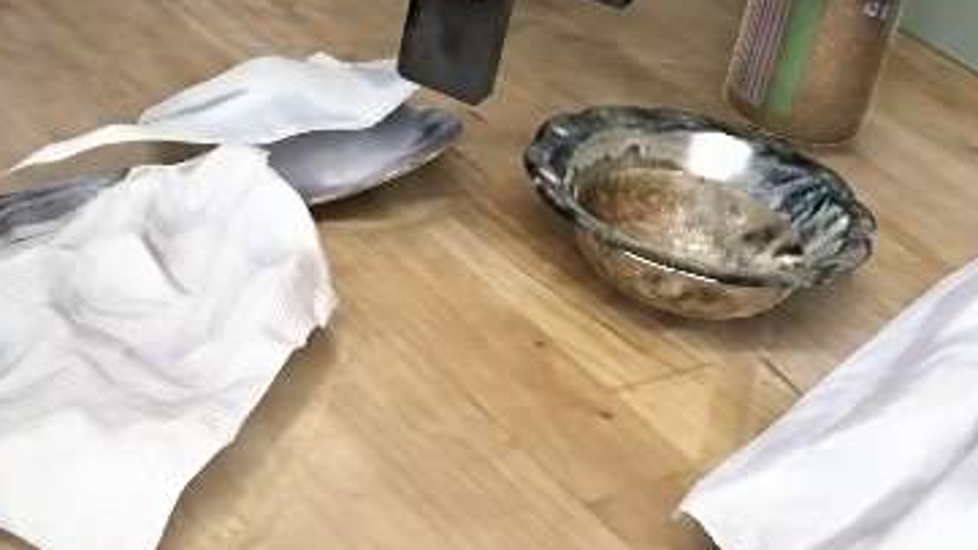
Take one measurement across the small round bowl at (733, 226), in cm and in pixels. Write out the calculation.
Actual size ≈ 8.6 cm
Opposite edges: (523, 160), (858, 266)
Size in the image = sqrt((858 - 523)^2 + (266 - 160)^2) = 351 px
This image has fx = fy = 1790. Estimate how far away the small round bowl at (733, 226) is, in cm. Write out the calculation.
Distance = focal length * actual size / size in the image = 1790 * 8.6 / 351 = 43.9 cm
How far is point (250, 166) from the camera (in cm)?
40.6
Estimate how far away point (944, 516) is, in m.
0.29
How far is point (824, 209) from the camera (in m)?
0.46
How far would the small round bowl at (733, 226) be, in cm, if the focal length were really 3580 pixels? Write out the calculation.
Distance = focal length * actual size / size in the image = 3580 * 8.6 / 351 = 87.7 cm
